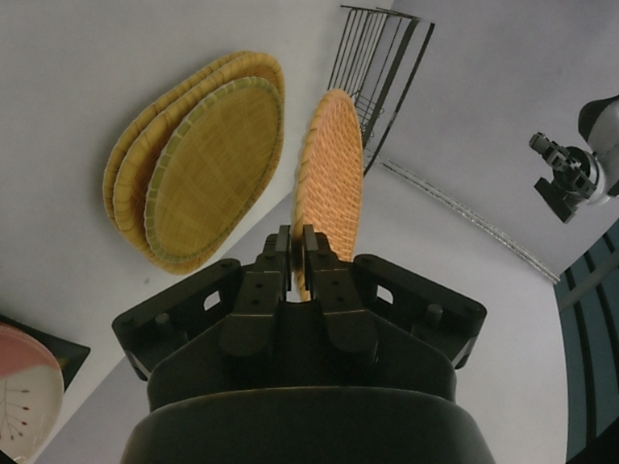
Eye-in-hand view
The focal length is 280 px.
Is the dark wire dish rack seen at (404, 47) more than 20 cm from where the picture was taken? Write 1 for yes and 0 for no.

1

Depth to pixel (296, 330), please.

7.7 cm

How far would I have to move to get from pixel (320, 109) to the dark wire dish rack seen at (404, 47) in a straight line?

23.8 cm

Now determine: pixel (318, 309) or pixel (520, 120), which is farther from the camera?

pixel (520, 120)

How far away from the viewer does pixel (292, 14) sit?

24.3 cm

